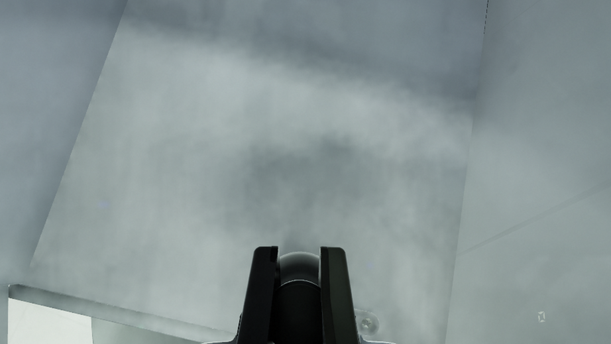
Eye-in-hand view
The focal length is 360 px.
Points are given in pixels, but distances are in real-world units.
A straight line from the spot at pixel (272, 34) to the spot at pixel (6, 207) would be 0.177 m long.
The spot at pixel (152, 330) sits 0.203 m from the camera.
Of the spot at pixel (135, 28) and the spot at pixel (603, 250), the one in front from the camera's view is the spot at pixel (603, 250).
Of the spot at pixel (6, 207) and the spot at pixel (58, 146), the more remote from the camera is the spot at pixel (58, 146).
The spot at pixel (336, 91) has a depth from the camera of 0.231 m.
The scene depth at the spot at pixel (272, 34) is 0.239 m.
